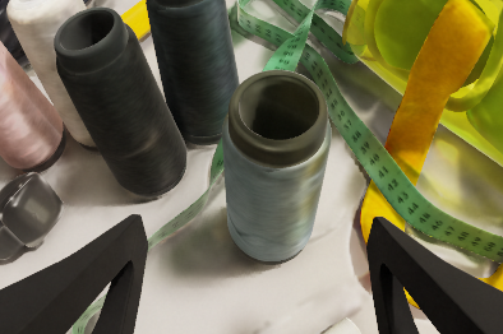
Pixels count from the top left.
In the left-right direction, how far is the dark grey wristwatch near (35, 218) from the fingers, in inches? Left by 5.5 in.
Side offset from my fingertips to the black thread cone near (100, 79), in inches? Left by 2.5 in.
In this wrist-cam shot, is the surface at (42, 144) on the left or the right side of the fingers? Left.
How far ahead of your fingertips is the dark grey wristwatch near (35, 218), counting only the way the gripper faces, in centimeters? 6.0 cm.
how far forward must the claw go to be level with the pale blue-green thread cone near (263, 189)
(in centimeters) 1.5 cm.
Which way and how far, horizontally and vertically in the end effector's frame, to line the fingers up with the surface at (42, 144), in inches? Left by 5.7 in and down by 1.2 in.
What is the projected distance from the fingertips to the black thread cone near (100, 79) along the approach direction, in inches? 1.9 in.
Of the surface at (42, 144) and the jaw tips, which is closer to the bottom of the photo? The jaw tips.
